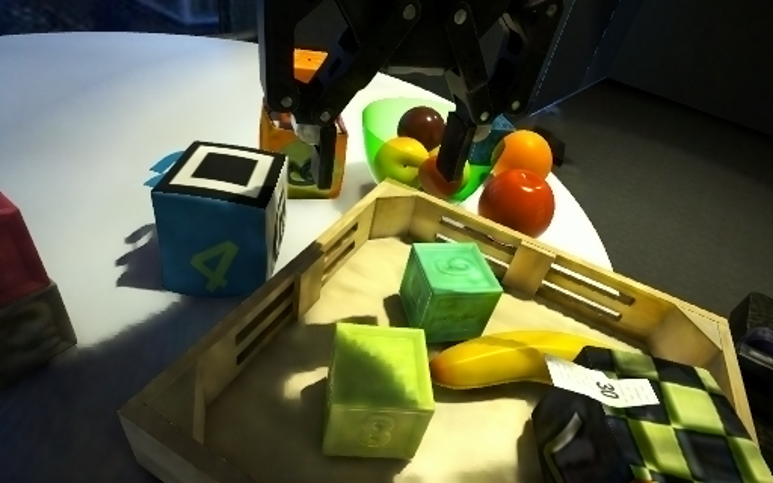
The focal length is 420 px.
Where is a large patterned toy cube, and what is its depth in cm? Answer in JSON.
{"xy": [203, 245], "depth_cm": 29.8}
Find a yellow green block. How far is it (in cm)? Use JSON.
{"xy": [385, 364], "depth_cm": 23.3}
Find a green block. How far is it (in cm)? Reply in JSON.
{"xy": [455, 278], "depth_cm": 30.0}
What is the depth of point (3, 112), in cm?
46.7
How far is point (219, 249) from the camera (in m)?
0.30
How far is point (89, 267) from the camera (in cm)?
32.1
